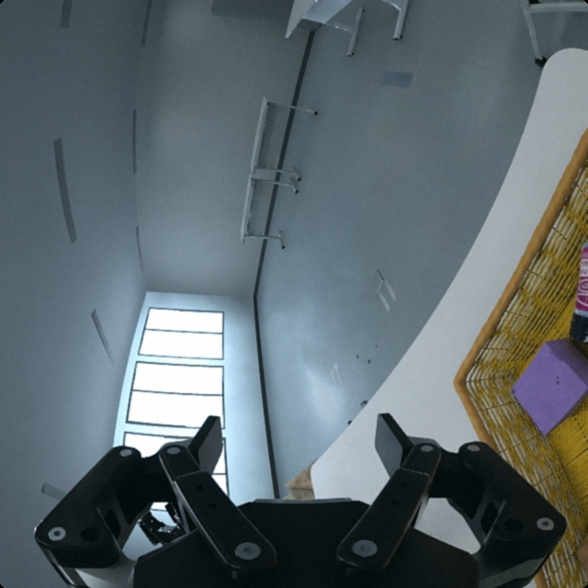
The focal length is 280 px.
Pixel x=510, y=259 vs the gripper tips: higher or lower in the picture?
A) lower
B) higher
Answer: B) higher
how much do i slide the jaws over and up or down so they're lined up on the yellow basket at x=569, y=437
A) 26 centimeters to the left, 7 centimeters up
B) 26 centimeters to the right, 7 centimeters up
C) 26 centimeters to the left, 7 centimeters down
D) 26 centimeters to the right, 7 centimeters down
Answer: D) 26 centimeters to the right, 7 centimeters down
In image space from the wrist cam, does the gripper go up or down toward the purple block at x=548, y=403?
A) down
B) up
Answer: A) down
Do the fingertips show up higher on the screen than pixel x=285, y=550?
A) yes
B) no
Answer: A) yes
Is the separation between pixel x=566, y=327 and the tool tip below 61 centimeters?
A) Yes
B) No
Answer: A) Yes
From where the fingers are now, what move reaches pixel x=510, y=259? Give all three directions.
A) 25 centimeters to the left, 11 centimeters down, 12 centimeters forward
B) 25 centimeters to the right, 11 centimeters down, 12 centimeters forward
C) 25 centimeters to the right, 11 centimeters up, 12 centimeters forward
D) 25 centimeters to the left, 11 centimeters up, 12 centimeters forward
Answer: C) 25 centimeters to the right, 11 centimeters up, 12 centimeters forward
